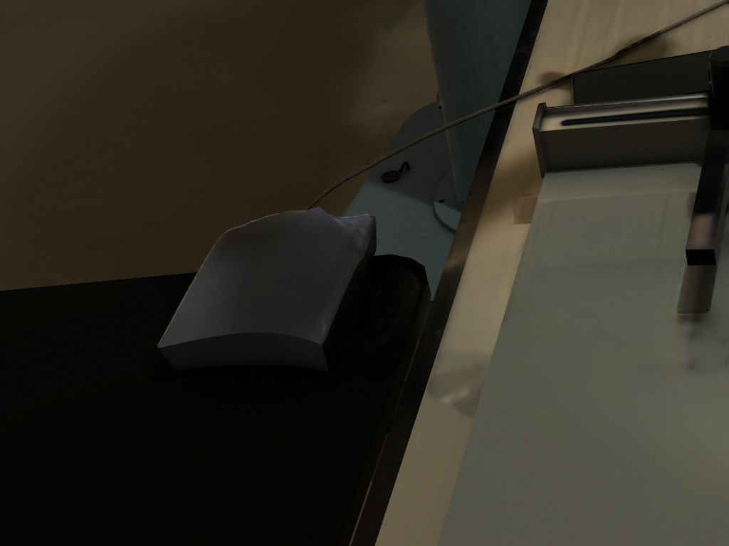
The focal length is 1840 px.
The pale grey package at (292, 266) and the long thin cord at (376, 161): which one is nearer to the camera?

pale grey package

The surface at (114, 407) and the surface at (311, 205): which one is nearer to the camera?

surface at (114, 407)

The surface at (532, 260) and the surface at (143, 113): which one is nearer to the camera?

surface at (532, 260)

